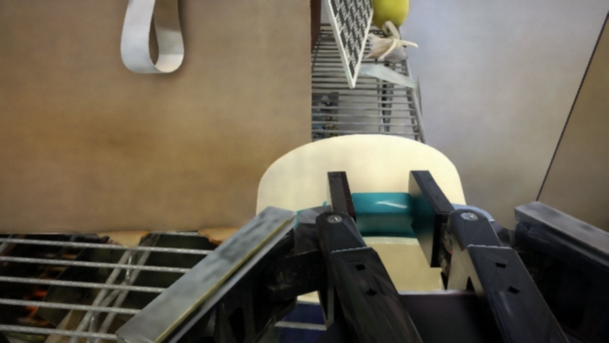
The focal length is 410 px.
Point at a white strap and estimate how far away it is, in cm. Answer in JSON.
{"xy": [173, 47], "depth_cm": 30.8}
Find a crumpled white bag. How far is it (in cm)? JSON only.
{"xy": [388, 51], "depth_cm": 63.4}
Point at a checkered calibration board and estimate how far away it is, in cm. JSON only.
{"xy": [344, 21], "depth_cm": 51.4}
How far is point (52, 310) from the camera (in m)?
0.70
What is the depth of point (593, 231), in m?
0.11
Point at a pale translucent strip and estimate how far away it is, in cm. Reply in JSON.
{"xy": [381, 73], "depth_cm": 59.5}
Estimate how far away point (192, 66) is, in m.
0.32
